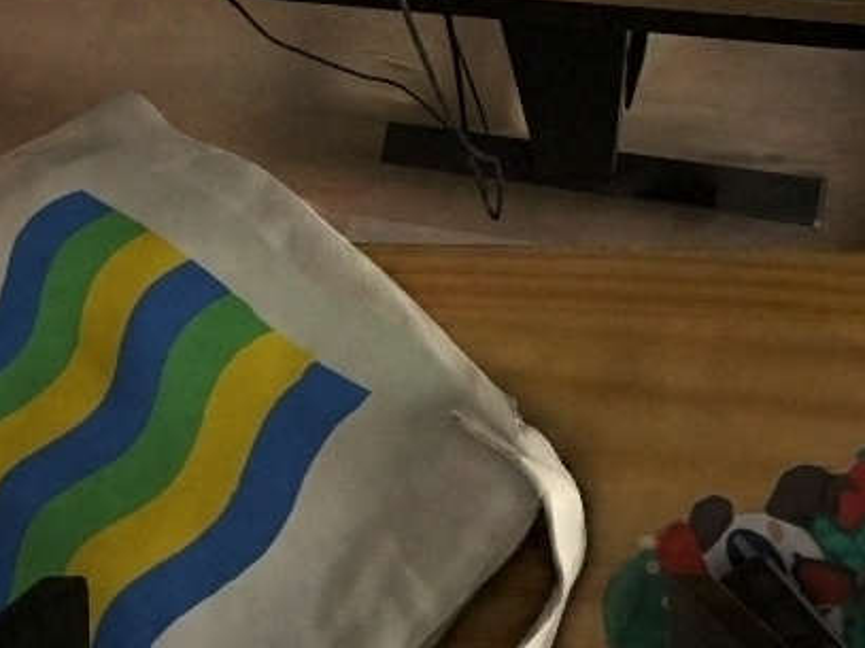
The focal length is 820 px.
Operator: Nearest to the fingers out of the spot at pixel 37,224 and the spot at pixel 134,103?
Robot: The spot at pixel 37,224
Operator: how far ahead along the gripper direction is the spot at pixel 60,285
Report lengths in millimetres.
Robot: 197 mm
Operator: What's the horizontal offset of the spot at pixel 60,285 from the tool tip in this view, in millimetres?
Robot: Left: 136 mm
Operator: Please report the up or down distance, in the wrist camera image, between the gripper's pointing line and the spot at pixel 60,285. Report lengths in millimetres.
Robot: Up: 51 mm
